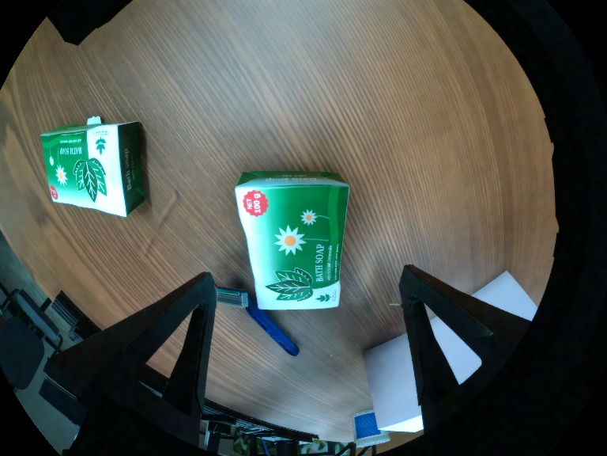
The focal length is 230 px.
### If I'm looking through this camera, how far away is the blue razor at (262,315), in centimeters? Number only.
17

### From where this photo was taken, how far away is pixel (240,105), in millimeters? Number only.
106

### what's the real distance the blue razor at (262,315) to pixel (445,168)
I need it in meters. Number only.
0.17

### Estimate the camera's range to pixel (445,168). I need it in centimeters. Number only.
13

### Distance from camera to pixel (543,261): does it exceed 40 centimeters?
No.

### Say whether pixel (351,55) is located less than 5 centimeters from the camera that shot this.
No.

